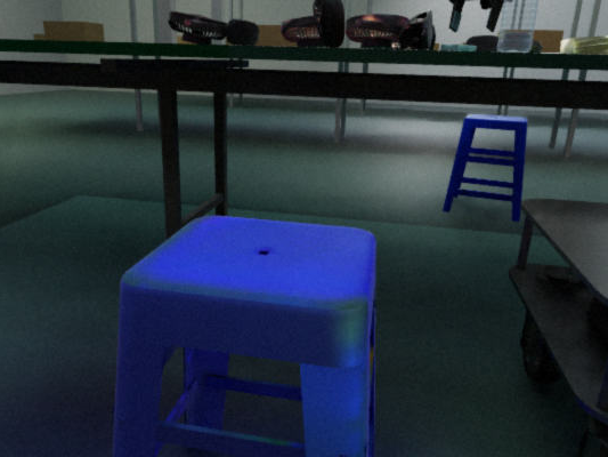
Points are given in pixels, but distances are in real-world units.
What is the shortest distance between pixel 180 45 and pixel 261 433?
2.800ft

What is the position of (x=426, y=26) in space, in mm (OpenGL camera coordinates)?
(262, 433, -1108)

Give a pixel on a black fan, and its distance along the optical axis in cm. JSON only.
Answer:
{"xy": [199, 24], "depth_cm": 120.2}

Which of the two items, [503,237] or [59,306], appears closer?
[59,306]

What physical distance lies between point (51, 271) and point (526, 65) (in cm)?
153.4

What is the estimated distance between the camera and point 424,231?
227.2 centimetres

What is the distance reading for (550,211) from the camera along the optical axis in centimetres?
108.0

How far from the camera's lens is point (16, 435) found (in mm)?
973

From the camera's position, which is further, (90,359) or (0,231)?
(0,231)

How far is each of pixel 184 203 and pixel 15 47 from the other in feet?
4.480

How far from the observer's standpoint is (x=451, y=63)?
1060 millimetres

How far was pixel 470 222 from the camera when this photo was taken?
95.74 inches

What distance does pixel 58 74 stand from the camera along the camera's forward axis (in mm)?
1600

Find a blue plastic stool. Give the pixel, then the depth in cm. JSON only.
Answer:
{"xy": [199, 277], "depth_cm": 58.8}

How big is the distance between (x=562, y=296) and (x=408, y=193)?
1878 millimetres

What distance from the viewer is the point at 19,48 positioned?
1222mm

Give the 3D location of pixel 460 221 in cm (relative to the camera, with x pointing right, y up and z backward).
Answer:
(73.9, 3.5, -244.3)

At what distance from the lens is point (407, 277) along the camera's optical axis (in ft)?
5.849
